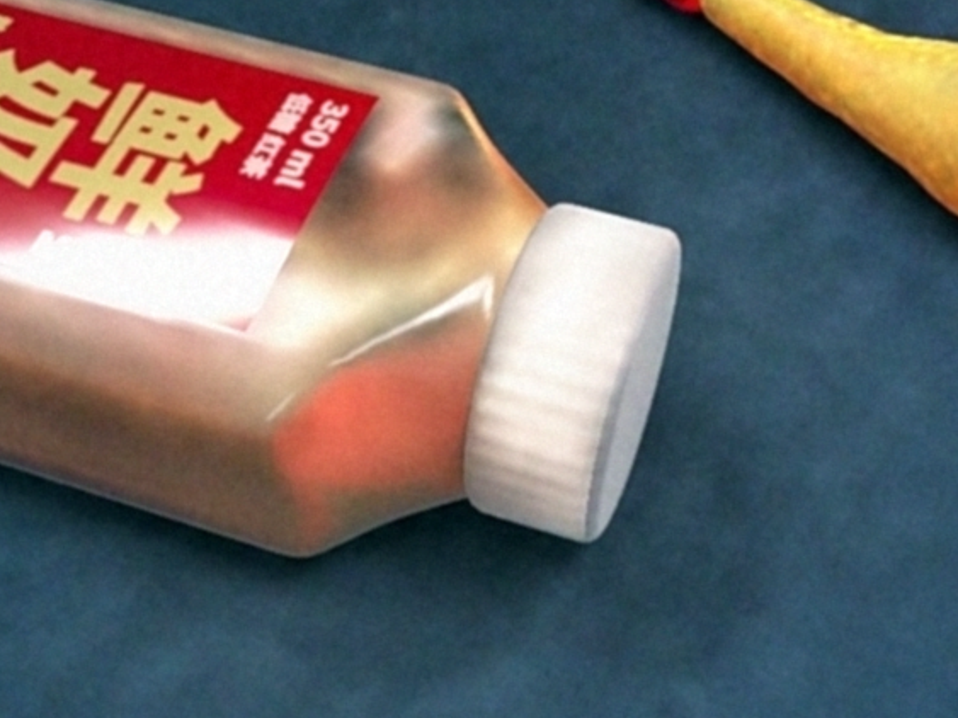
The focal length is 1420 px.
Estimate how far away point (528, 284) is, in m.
0.165
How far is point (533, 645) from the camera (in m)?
0.181
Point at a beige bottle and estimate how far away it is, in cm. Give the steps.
Location: (65, 213)
Edge pixels: (112, 499), (226, 30)
Size in pixels = sqrt((226 - 112)^2 + (499 - 30)^2) = 483 px
Actual size ≈ 6.4 cm
Depth = focal length * actual size / size in pixels = 1420 * 6.4 / 483 = 18.8 cm
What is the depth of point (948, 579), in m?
0.187
